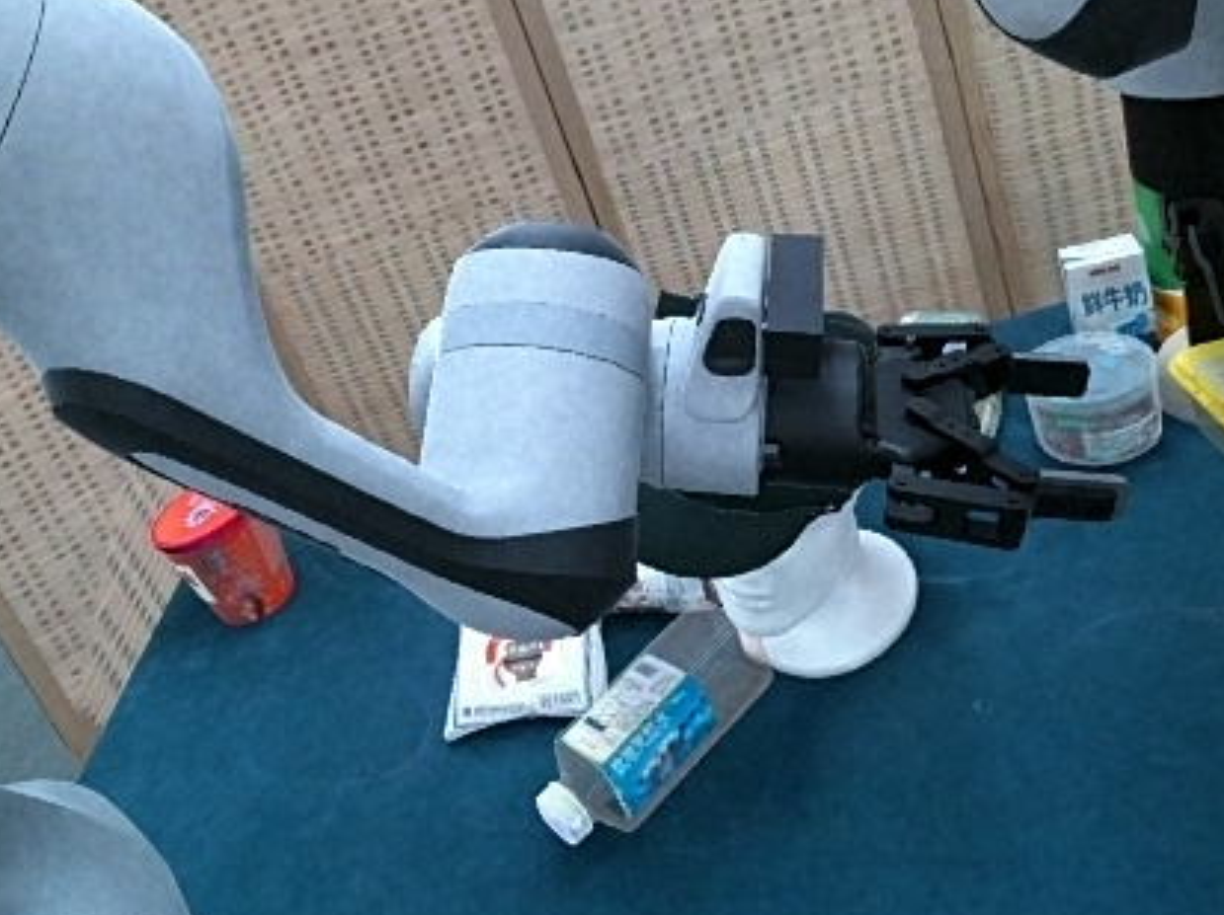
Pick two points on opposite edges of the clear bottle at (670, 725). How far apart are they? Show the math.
Actual size ≈ 7.9 cm
Edge pixels: (619, 673), (701, 756)
Size in pixels = √((701 - 619)² + (756 - 673)²) = 117 px
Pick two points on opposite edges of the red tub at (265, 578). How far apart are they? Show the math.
Actual size ≈ 9.0 cm
Edge pixels: (199, 593), (284, 555)
Size in pixels = √((284 - 199)² + (593 - 555)²) = 93 px
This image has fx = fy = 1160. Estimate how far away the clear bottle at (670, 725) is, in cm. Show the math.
Depth = focal length × actual size / size in pixels = 1160 × 7.9 / 117 = 78.3 cm
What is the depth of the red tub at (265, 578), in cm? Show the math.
Depth = focal length × actual size / size in pixels = 1160 × 9.0 / 93 = 112.3 cm
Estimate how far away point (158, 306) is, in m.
0.355
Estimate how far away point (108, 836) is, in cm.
42.1
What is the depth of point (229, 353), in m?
0.372
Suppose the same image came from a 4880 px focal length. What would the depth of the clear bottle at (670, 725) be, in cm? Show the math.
Depth = focal length × actual size / size in pixels = 4880 × 7.9 / 117 = 329.5 cm
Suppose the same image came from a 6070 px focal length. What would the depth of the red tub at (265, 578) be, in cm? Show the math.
Depth = focal length × actual size / size in pixels = 6070 × 9.0 / 93 = 587.4 cm
